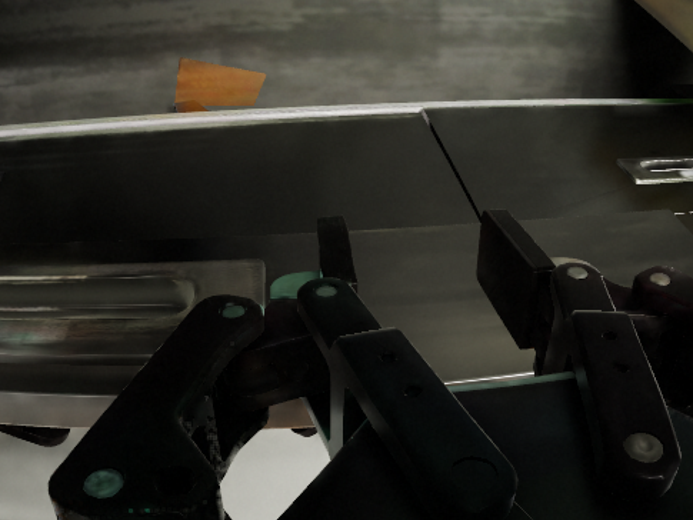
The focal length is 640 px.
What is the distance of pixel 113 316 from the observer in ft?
0.743

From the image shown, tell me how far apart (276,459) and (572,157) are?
500 mm

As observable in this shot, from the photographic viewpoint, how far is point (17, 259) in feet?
0.776

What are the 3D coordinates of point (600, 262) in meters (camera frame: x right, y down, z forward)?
(0.101, 0.003, 0.239)

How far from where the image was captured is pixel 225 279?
0.735 ft

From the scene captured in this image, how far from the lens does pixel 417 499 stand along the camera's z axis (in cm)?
8.0

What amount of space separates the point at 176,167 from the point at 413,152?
0.259m

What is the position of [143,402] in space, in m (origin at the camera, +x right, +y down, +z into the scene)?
(-0.031, 0.023, 0.093)

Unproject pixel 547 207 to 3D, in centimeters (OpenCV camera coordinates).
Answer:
(19.4, -4.7, 58.8)

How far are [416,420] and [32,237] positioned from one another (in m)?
0.549

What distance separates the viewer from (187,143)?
708 millimetres

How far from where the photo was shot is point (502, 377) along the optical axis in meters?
0.192

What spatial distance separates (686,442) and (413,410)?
0.044 m

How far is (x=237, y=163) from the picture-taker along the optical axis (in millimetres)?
665

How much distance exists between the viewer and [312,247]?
248 mm

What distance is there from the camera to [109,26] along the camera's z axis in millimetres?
836

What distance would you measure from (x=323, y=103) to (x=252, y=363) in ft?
2.849
